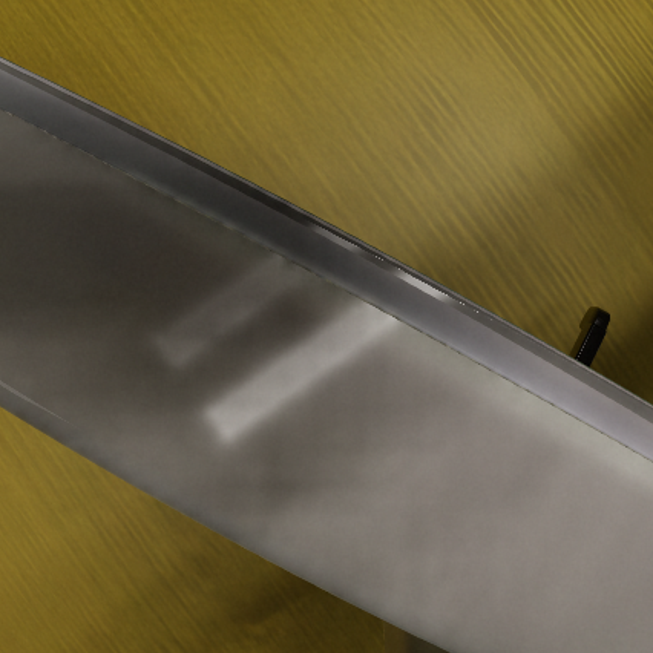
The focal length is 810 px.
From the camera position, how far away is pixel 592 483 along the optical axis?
73 mm

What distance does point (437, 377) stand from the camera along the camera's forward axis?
0.072 metres

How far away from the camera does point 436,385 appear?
0.072m

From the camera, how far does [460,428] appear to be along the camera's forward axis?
0.237 feet

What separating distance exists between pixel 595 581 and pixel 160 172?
0.184 ft

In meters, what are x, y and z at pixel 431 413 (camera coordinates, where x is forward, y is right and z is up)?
(0.072, 0.009, -0.008)

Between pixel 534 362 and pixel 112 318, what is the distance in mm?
38

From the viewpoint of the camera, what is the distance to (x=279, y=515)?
0.238 feet

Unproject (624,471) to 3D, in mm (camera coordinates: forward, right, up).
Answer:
(72, 28, -14)

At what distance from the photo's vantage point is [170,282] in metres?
0.072

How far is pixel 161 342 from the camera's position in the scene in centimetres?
7.2

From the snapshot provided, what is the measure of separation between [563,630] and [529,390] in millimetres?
24

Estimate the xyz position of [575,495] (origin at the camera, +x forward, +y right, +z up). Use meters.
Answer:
(0.073, 0.023, -0.016)

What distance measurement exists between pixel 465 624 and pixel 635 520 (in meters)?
0.019

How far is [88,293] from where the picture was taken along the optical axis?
0.072 metres

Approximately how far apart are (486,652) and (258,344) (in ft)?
0.121

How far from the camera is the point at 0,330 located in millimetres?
72
